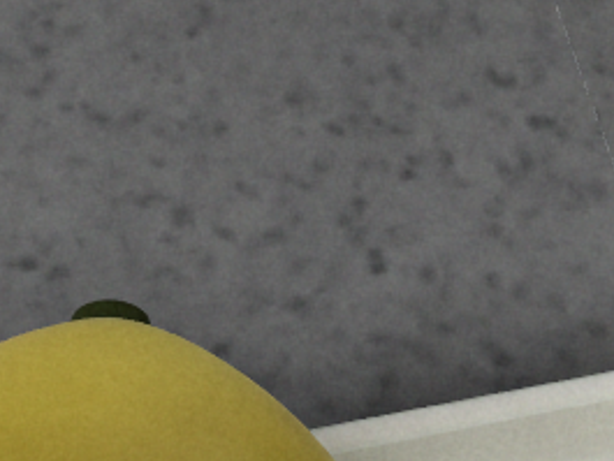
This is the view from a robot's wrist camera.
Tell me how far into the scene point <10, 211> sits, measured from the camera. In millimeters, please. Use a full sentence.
Relative to the camera, point <10, 211> sits at a depth of 210 millimeters.

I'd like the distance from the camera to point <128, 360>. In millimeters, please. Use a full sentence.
Relative to the camera, point <128, 360> sits at a depth of 146 millimeters.

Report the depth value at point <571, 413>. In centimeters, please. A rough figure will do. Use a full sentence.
The distance between the lens and point <571, 413> is 20 centimeters.

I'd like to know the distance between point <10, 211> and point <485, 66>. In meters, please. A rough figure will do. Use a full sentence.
A straight line from point <10, 211> to point <485, 66> would be 0.07 meters long.

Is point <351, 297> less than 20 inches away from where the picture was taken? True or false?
true

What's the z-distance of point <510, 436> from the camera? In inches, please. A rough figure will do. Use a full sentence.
Point <510, 436> sits 8 inches from the camera.

